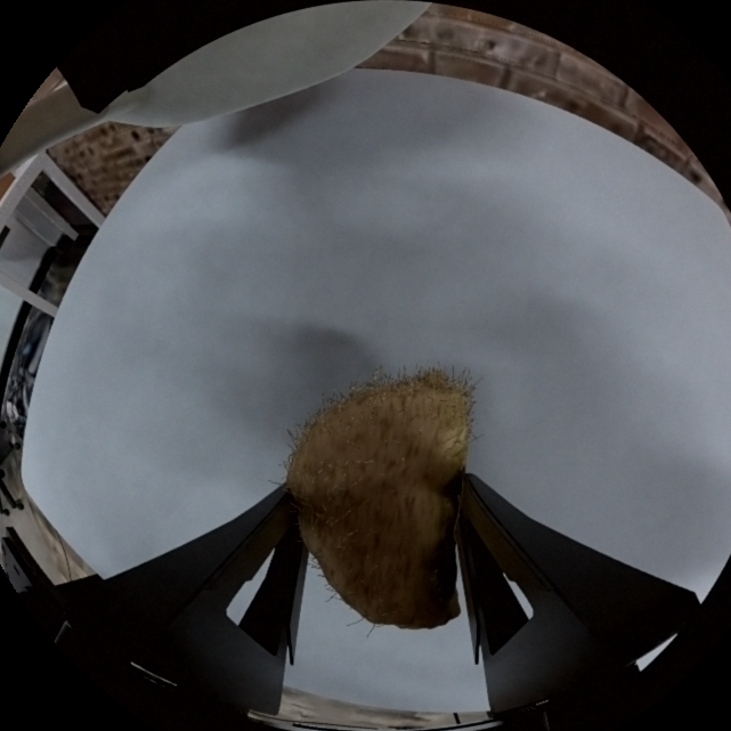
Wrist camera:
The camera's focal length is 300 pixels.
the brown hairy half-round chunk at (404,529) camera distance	8.2 centimetres
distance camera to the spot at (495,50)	23.9 centimetres
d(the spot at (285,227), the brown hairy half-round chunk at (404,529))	18.5 centimetres
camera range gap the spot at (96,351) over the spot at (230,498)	3.1 centimetres
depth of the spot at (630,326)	14.8 centimetres
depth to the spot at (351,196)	18.6 centimetres
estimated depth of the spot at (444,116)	21.3 centimetres
